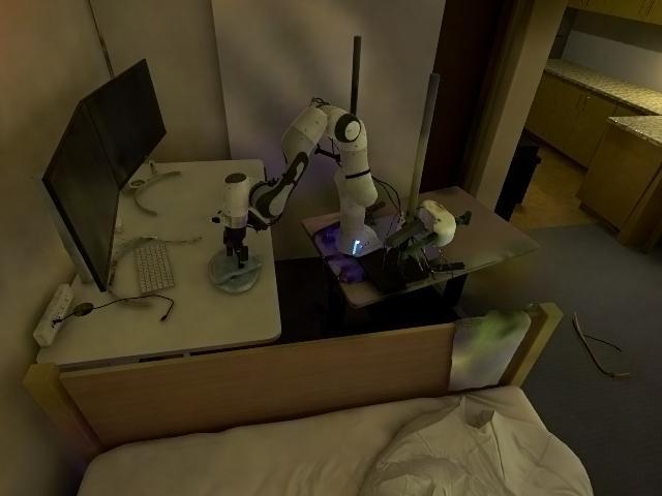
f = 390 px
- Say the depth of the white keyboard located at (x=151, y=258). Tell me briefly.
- Estimated at 1.52m.
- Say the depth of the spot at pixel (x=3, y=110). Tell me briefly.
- Estimated at 1.14m.
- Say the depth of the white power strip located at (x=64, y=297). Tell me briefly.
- Estimated at 1.27m.
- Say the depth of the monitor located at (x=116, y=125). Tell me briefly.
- Estimated at 1.55m.
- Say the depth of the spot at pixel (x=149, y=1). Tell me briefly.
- Estimated at 1.90m.
